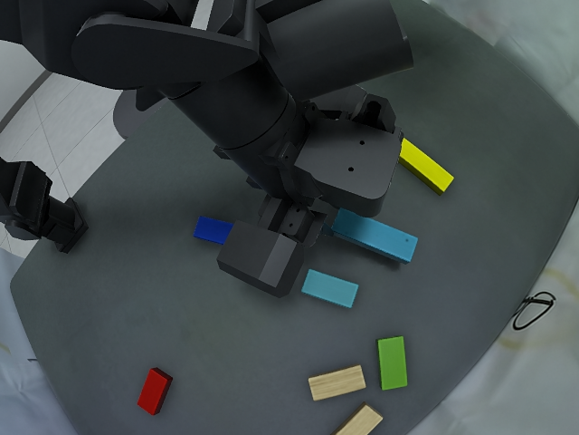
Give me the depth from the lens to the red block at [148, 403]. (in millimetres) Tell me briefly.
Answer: It's 279 mm away.
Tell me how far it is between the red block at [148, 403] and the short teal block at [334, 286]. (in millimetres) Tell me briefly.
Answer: Looks like 259 mm.
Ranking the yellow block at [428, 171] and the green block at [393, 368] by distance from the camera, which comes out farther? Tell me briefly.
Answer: It would be the yellow block.
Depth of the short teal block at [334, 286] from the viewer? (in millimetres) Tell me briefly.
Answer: I'd estimate 303 mm.
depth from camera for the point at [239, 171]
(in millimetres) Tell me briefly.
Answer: Estimated at 379 mm.
